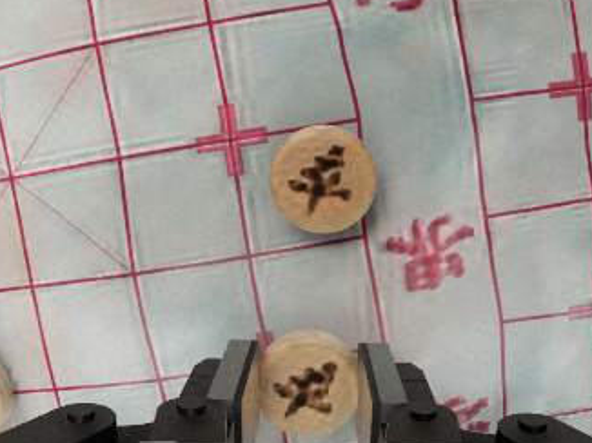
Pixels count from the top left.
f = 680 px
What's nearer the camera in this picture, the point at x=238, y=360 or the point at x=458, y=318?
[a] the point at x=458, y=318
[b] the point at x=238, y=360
b
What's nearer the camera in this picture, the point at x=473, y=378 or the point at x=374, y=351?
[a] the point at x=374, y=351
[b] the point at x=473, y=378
a
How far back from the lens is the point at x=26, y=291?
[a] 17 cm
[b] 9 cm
a
